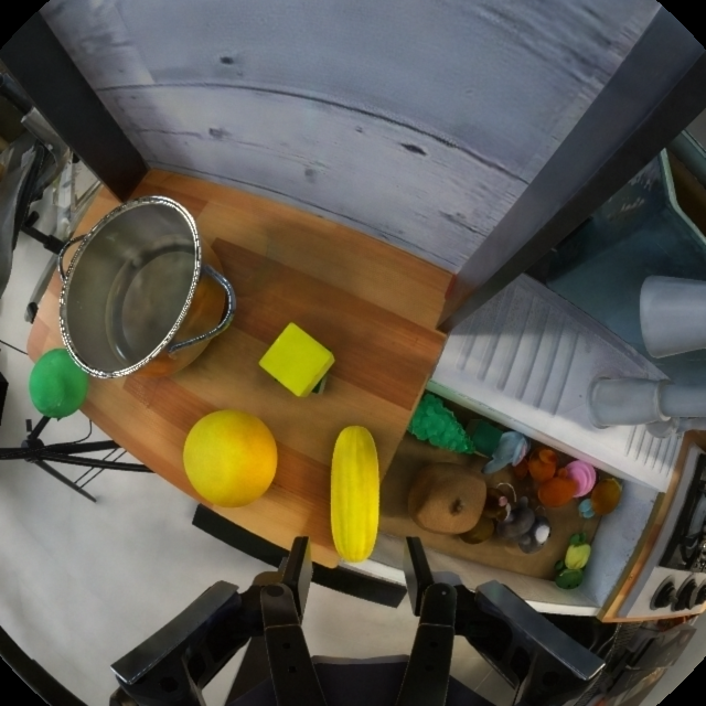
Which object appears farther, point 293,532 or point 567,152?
point 293,532

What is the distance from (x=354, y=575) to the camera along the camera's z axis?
27.55 inches

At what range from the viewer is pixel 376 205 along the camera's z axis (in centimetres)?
20.0

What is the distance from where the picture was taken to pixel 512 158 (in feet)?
0.369

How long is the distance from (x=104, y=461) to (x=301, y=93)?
2.336 ft

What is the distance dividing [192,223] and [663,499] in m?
0.512

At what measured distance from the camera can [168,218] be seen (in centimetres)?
20.3

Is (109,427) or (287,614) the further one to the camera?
(109,427)

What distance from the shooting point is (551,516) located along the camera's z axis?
0.295 m

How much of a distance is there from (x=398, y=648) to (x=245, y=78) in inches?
47.54

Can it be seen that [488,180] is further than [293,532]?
No

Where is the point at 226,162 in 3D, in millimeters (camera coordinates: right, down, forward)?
(-100, -151, 211)

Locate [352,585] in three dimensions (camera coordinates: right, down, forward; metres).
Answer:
(-0.001, 0.611, 0.691)

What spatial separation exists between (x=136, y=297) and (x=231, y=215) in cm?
11.0

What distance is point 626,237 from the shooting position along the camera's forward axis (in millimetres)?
101

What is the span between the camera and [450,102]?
10.0 centimetres

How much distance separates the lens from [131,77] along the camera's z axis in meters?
0.124
